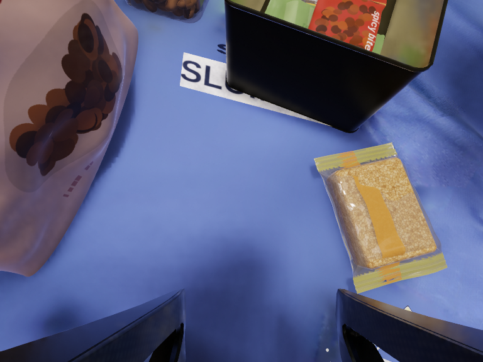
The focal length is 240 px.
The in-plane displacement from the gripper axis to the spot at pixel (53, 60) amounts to 9.4 centimeters to the left and 9.9 centimeters up.
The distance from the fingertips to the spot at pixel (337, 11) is 20.8 centimeters.
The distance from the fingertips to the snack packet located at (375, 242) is 11.3 centimeters.
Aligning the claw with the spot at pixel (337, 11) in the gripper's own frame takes 6.6 centimeters to the right and 16.3 centimeters up.
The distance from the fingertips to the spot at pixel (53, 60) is 14.1 centimeters.
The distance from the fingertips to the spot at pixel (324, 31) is 18.7 centimeters.
